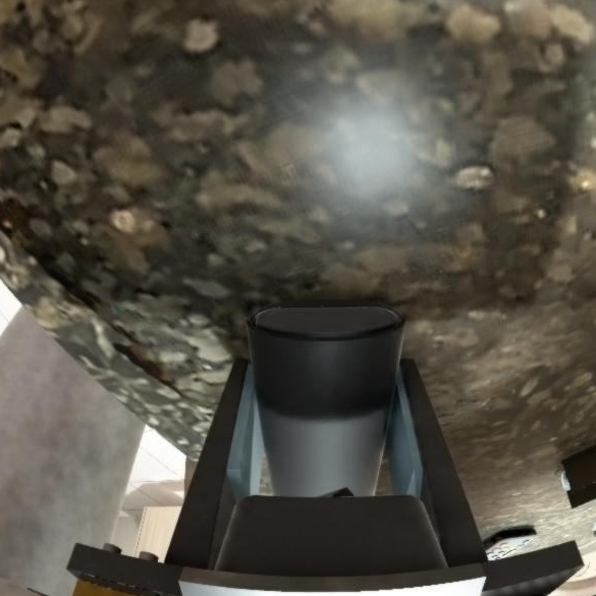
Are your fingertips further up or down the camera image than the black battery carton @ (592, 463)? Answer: up
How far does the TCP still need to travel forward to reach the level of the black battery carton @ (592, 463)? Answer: 1.9 cm
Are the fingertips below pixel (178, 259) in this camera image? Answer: yes
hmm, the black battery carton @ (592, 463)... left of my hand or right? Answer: right
